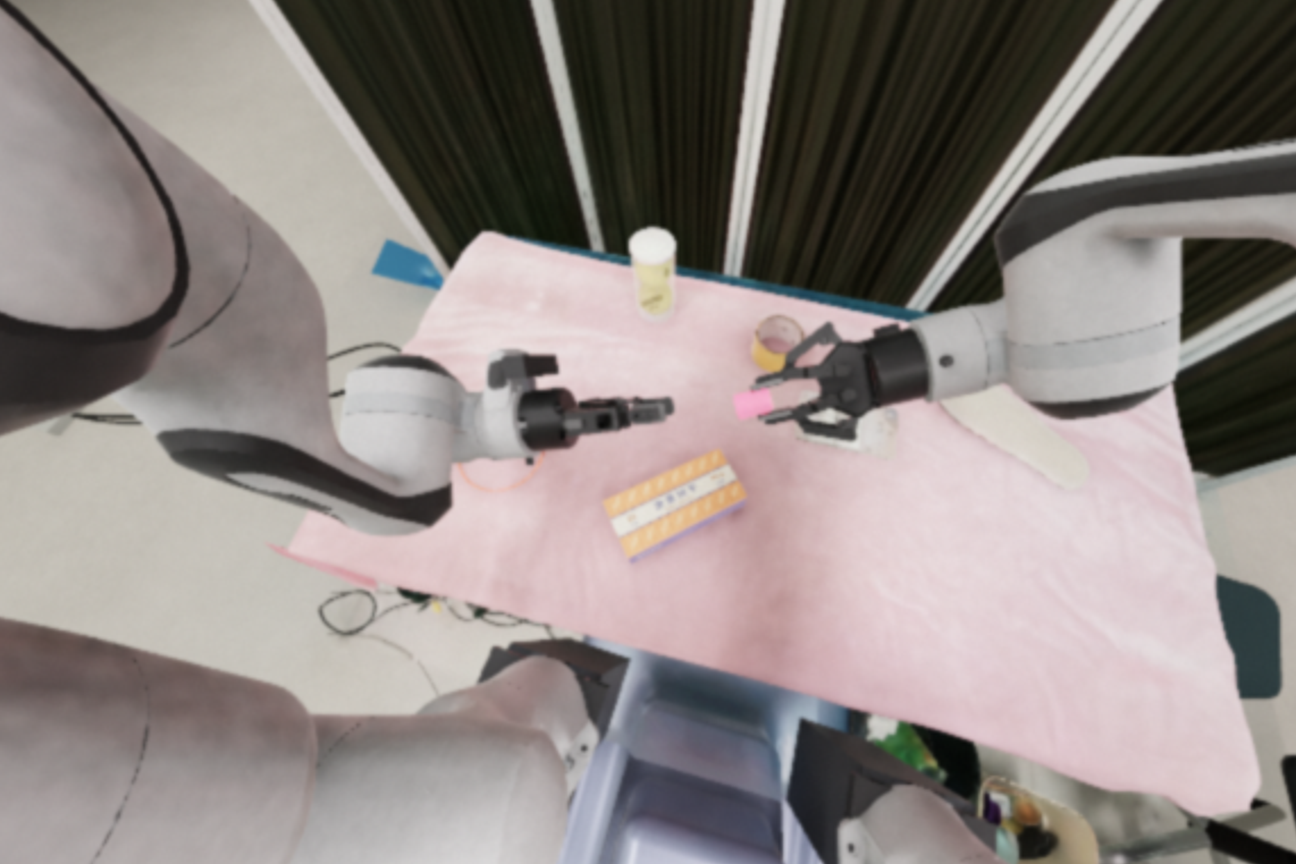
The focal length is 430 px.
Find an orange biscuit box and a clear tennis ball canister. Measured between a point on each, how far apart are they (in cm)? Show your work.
Orange biscuit box: pixel (666, 502), depth ≈ 63.9 cm
Clear tennis ball canister: pixel (650, 302), depth ≈ 78.0 cm
Offset in the image plane ≈ 34.8 cm
Depth offset = 78.0 - 63.9 = 14.1 cm
Total distance = √(offset in the image plane² + depth offset²) = √(34.8² + 14.1²) = 37.5 cm
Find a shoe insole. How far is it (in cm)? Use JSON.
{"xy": [1040, 443], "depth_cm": 71.9}
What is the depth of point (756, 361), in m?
0.782
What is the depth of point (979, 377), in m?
0.402
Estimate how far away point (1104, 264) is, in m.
0.280
